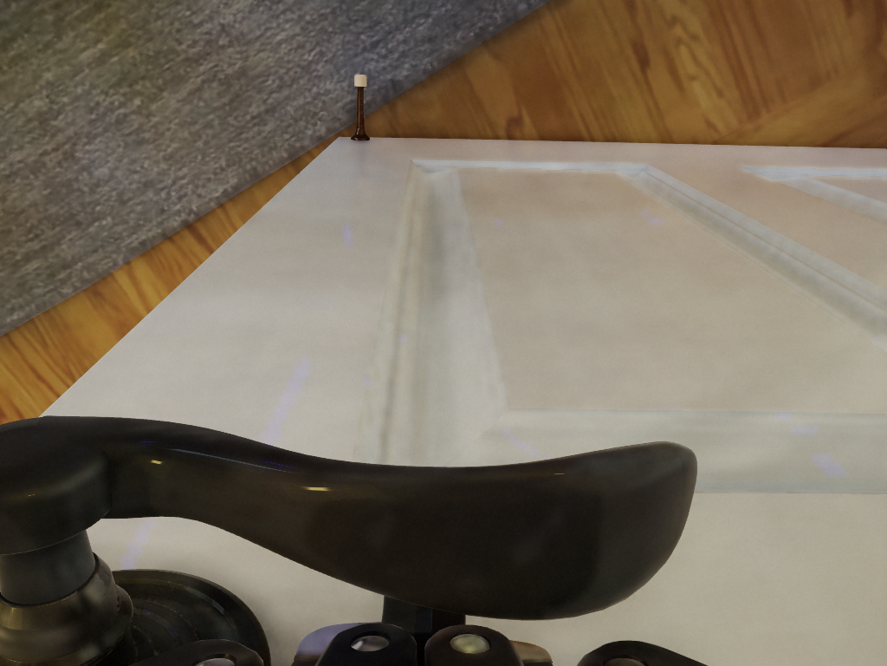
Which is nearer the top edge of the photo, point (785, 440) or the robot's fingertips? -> Point (785, 440)
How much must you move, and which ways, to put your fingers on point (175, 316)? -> 112 mm left, 52 mm up, 178 mm forward
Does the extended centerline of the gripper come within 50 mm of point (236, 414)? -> No
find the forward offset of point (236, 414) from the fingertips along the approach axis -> 96 mm
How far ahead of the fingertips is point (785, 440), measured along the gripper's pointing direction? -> 97 mm
